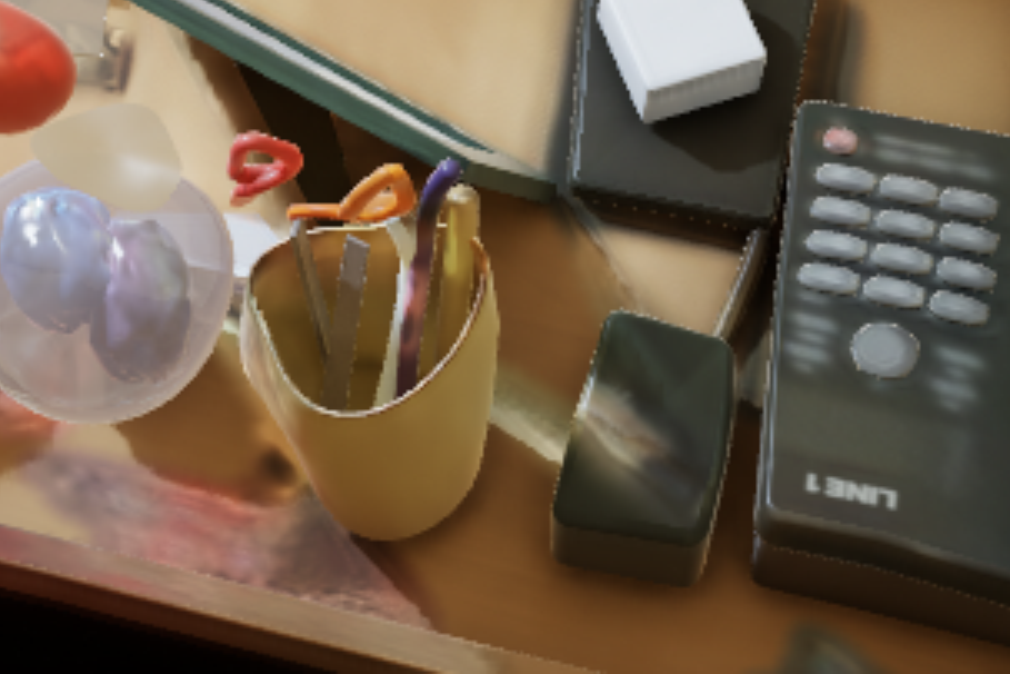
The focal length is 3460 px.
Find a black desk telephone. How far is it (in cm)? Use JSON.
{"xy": [905, 398], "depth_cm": 131.5}
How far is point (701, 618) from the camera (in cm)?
133.9
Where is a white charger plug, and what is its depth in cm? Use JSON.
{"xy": [688, 55], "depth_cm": 140.2}
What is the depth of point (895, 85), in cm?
144.4
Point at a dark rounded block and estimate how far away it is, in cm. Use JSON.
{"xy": [655, 488], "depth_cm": 131.2}
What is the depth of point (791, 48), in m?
1.437
